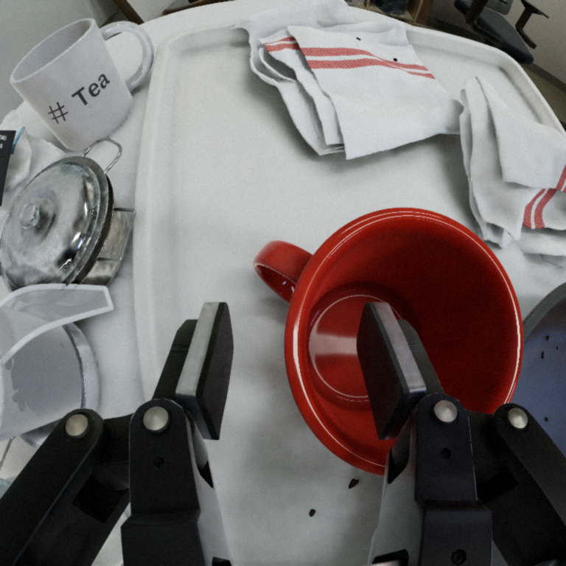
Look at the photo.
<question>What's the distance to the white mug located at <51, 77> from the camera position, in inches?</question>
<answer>4.7 in from the camera.</answer>
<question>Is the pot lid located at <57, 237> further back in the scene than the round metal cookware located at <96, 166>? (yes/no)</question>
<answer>No.</answer>
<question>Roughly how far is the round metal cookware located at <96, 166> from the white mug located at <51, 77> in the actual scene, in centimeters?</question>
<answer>The distance is about 8.7 cm.</answer>
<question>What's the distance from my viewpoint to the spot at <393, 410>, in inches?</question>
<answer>It's about 2.4 in away.</answer>
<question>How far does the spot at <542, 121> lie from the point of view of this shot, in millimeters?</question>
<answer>About 217 mm from the camera.</answer>
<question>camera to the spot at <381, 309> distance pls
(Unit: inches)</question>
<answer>About 3.2 in.</answer>
